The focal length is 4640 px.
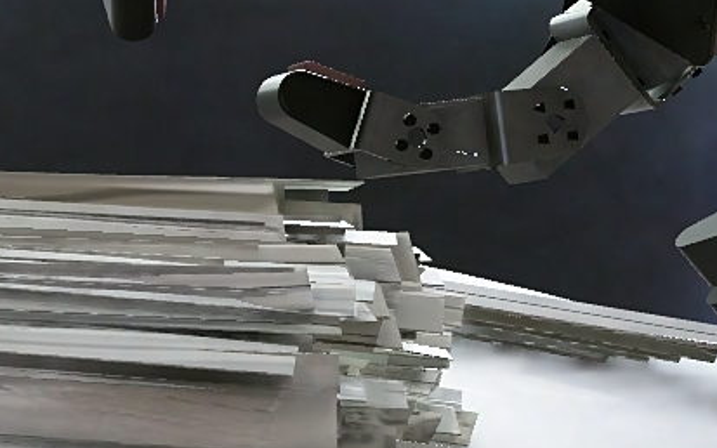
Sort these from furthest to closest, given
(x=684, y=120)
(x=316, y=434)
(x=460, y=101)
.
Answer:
(x=684, y=120) → (x=316, y=434) → (x=460, y=101)

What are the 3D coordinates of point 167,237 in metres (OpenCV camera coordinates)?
(-0.071, 0.005, 1.733)

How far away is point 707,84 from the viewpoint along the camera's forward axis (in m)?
2.668

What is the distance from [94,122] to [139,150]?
0.101 feet

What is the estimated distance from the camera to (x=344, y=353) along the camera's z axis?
76.26 inches

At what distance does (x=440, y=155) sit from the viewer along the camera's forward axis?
1437 millimetres

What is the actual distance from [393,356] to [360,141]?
1.713ft

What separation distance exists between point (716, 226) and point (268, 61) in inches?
26.80

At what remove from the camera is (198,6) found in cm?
269.9

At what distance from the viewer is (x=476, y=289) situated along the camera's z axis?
2177 millimetres

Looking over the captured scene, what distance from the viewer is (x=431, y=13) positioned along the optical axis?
106.09 inches

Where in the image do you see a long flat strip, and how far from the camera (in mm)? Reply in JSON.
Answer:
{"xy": [658, 325], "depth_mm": 2152}

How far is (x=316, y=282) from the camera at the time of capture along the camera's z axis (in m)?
1.680

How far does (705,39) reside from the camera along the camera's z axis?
1429 millimetres

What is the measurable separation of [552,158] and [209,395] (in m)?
0.194

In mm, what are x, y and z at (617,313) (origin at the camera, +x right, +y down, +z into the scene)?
(120, 42, 2163)

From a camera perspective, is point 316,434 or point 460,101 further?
point 316,434
